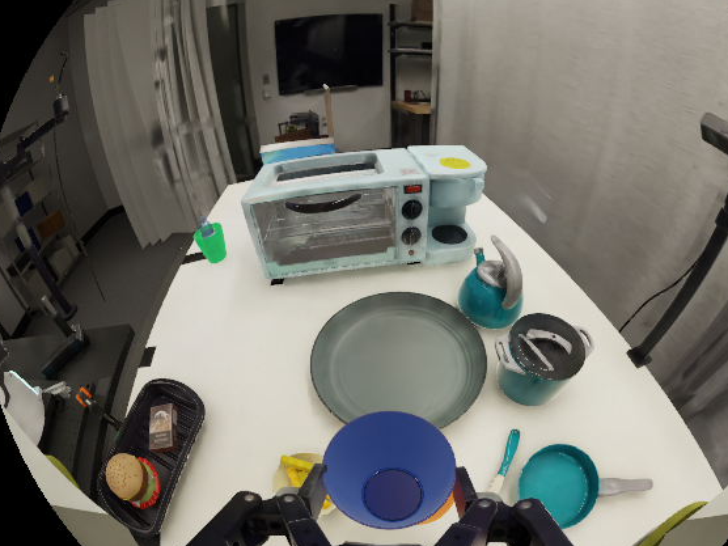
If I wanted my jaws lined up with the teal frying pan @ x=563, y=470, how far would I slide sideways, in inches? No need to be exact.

Right 8 in.

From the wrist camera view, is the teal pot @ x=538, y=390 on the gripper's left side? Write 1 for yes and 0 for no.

0

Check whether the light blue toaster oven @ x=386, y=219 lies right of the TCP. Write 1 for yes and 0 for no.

0

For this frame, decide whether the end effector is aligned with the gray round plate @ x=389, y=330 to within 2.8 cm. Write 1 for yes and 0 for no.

0

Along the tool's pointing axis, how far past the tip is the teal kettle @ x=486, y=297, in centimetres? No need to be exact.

29 cm.

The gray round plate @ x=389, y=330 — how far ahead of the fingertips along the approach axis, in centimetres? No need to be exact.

31 cm.

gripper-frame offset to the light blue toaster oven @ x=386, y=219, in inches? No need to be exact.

Left 1 in, up 10 in, forward 13 in.

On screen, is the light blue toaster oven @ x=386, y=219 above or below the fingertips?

Above.

